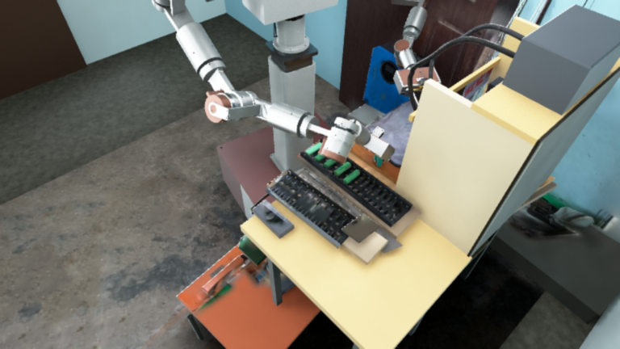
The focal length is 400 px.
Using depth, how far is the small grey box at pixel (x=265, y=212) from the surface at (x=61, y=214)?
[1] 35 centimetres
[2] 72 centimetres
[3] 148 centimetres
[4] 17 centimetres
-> [3]
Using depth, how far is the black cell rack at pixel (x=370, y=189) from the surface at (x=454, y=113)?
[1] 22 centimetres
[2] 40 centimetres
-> [2]
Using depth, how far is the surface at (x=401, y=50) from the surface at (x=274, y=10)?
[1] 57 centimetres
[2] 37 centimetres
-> [1]
